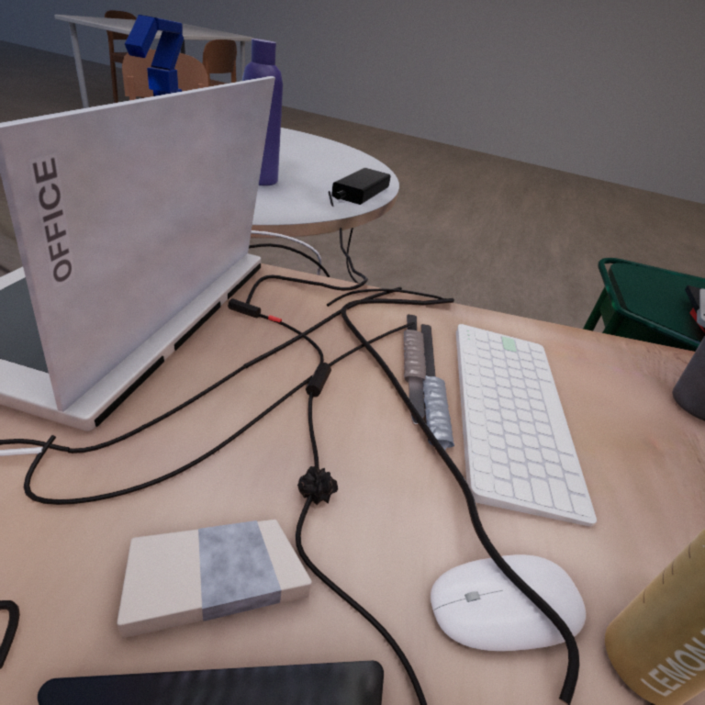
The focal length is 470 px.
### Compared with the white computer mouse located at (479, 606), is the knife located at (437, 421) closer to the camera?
Nope.

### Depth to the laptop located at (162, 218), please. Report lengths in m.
0.417

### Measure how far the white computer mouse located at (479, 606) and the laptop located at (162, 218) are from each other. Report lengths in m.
0.397

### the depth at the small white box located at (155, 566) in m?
0.301

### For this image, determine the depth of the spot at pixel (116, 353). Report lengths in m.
0.438

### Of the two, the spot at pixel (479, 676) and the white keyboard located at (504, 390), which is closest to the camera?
spot at pixel (479, 676)

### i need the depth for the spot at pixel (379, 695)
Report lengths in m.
0.255

